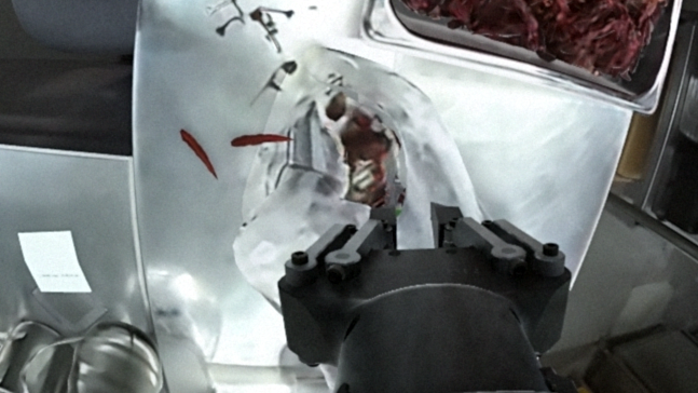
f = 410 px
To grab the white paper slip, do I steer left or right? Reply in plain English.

Left, that's it.

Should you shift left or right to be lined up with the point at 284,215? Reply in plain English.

Left for the point at 284,215.

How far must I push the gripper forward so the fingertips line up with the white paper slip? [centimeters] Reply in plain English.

Roughly 10.3 cm.

